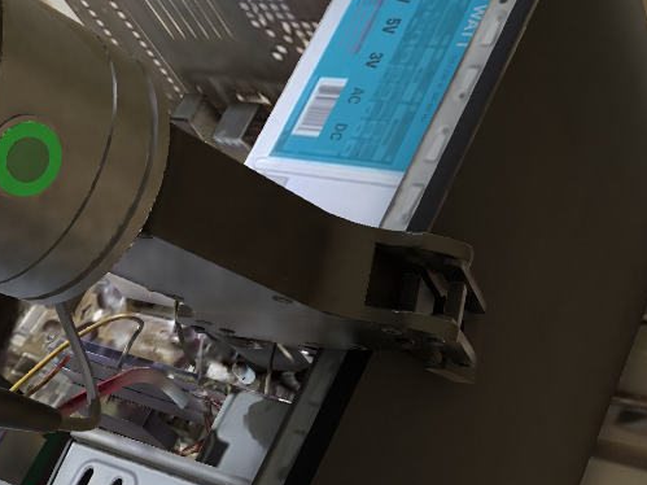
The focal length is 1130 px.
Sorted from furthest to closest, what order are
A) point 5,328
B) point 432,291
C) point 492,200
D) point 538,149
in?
point 5,328
point 538,149
point 492,200
point 432,291

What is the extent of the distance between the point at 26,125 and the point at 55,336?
429 millimetres

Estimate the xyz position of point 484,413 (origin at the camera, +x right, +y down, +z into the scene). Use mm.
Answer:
(53, 56, 370)

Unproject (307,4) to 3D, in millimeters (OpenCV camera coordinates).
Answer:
(-7, -108, 518)

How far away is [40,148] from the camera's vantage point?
0.638ft

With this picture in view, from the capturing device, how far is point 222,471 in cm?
32.1

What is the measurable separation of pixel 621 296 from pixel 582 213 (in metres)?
0.065

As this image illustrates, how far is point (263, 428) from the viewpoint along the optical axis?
329mm

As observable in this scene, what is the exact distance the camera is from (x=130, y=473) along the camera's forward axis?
338mm

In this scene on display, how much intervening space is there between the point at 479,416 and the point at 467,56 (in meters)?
0.116

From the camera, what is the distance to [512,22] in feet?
1.166

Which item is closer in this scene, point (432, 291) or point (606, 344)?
point (432, 291)

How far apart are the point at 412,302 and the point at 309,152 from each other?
116 mm

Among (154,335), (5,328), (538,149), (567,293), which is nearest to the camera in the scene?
(538,149)

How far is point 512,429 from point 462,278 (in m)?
0.128

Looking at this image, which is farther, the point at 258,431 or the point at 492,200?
the point at 492,200

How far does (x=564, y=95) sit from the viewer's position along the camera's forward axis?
15.12 inches

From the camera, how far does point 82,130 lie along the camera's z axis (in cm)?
20.2

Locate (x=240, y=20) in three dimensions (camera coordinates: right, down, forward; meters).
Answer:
(-0.040, -0.108, 0.552)

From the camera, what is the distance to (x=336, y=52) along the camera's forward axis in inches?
16.14

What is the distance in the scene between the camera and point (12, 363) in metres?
0.606

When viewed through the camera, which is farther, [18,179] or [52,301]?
[52,301]

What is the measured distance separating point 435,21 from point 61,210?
225mm
